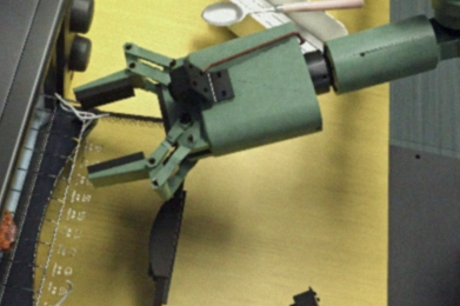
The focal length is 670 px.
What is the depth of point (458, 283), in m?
1.151
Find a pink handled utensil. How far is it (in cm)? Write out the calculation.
Location: (225, 17)
Endpoints: (201, 14), (362, 7)
Size in the image = √((362 − 201)² + (14 − 7)²) = 161 px
True size ≈ 19.2 cm
Depth = focal length × true size / size in the image = 670 × 19.2 / 161 = 79.9 cm
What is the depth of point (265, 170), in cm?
74.1
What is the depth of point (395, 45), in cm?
53.0
